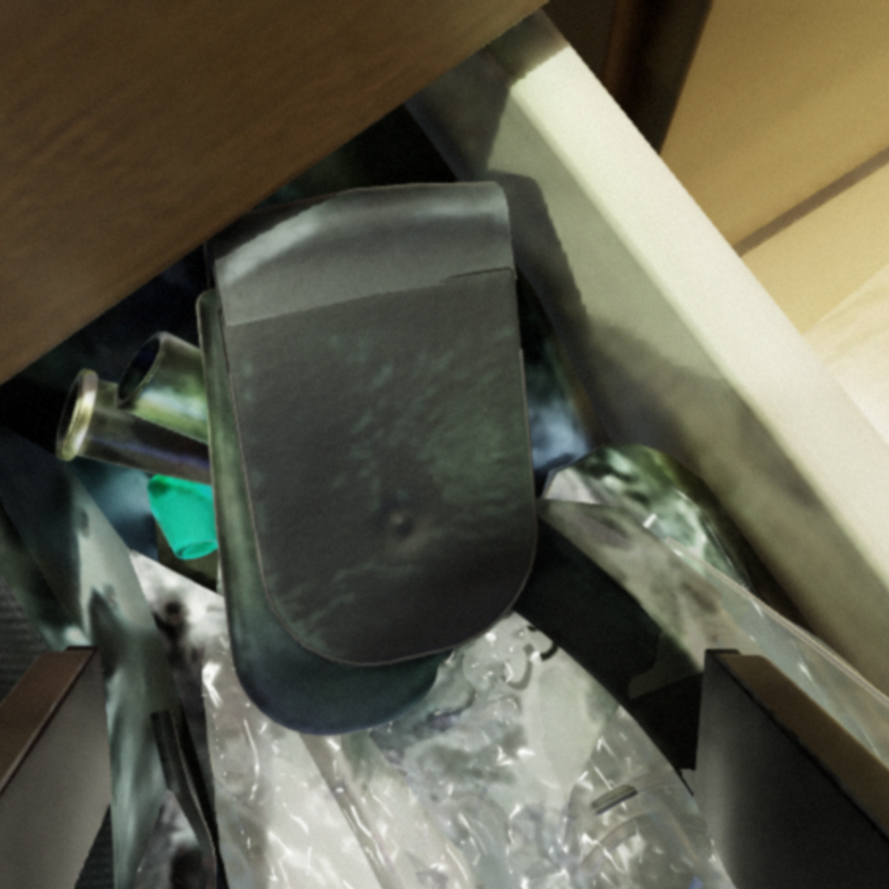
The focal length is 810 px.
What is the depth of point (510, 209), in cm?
17.4
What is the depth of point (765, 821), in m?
0.079
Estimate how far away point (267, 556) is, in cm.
13.4
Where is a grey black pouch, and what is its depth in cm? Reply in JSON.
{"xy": [398, 315], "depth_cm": 13.2}
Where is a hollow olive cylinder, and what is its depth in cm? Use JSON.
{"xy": [168, 387], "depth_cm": 13.2}
